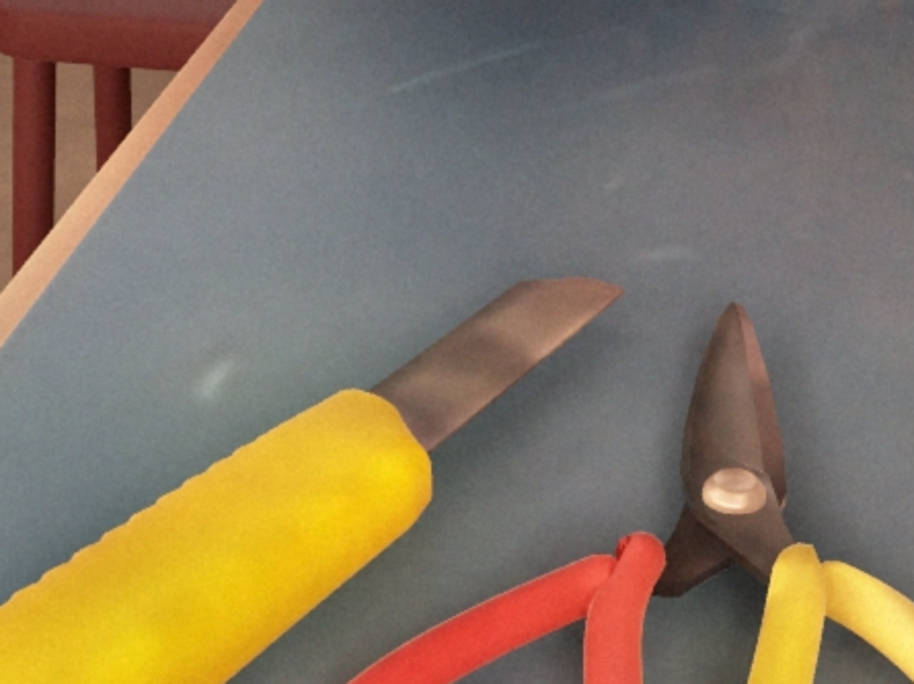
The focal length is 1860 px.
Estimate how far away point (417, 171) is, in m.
0.380
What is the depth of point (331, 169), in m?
0.380
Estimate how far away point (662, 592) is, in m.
0.255
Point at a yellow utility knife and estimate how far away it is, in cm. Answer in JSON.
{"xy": [144, 625], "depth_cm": 22.2}
